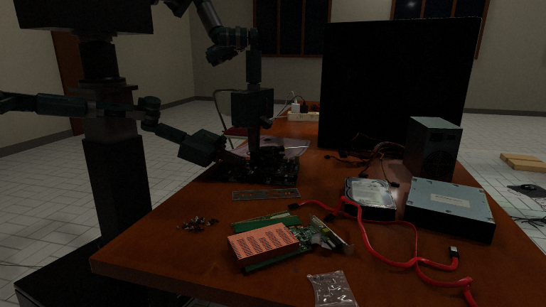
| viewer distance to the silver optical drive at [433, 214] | 0.564 m |
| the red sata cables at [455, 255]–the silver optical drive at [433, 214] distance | 0.088 m |
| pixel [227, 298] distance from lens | 0.431 m |
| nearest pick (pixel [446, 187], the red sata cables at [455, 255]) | the red sata cables at [455, 255] |
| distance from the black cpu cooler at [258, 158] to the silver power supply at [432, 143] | 0.455 m |
